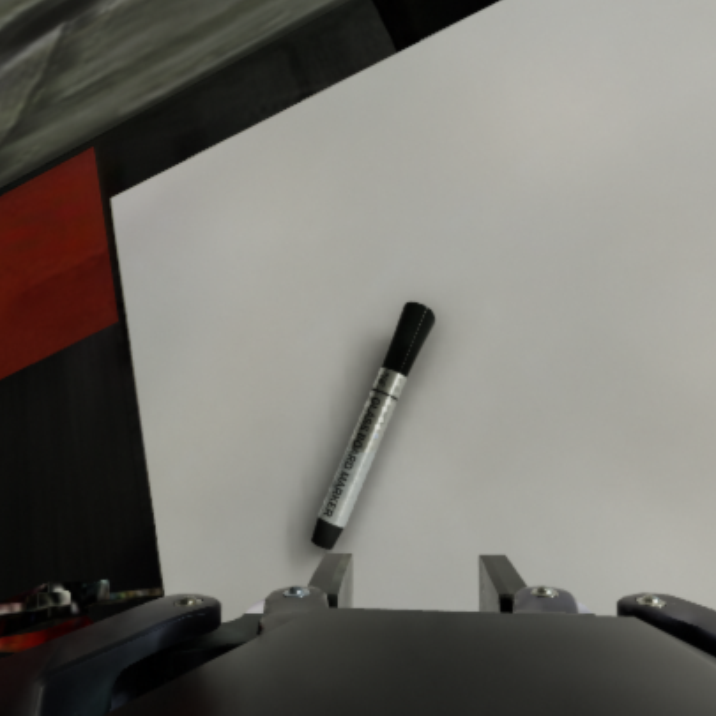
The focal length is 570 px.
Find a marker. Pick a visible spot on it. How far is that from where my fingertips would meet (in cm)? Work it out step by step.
Where the fingertips would meet: at (415, 594), depth ~ 15.3 cm
Marker: at (373, 421), depth ~ 30.0 cm
Forward = object depth - fingertip depth = 30.0 - 15.3 = 14.7 cm
Right of the fingertips ~ -1.9 cm
Down from the fingertips ~ -2.4 cm
Total distance = sqrt(forward**2 + right**2 + down**2) = sqrt(14.7**2 + (-1.9)**2 + (-2.4)**2) = 15.0 cm
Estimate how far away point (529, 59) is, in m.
0.39
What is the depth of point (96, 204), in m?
1.54
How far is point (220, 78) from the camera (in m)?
1.60
